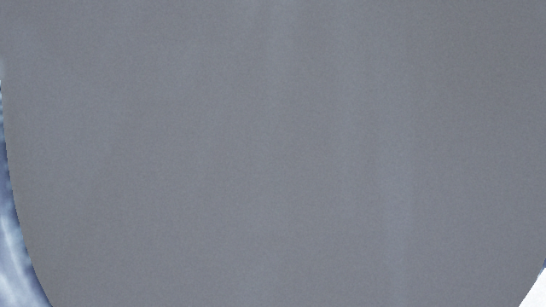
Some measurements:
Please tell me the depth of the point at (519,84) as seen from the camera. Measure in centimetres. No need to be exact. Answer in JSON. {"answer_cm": 7}
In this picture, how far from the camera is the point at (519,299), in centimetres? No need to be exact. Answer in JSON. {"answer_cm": 6}
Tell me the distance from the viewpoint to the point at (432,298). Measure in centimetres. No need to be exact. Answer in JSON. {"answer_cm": 6}
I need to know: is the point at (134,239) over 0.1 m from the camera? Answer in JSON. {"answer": false}
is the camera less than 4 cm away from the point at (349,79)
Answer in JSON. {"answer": false}
